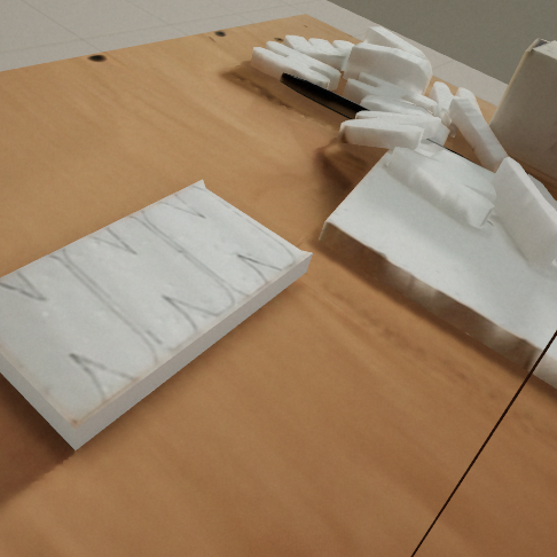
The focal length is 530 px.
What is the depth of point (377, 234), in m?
0.252
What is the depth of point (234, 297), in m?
0.202
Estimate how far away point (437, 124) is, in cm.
32.9
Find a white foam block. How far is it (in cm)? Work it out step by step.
Position in the image: (190, 273)
Endpoints: (8, 380), (233, 206)
Apparent span = sqrt((233 - 8)**2 + (380 - 206)**2) = 284 px
Actual span ~ 11.3 cm
Distance from the camera = focal length * actual span / apparent span = 530 * 11.3 / 284 = 21.1 cm
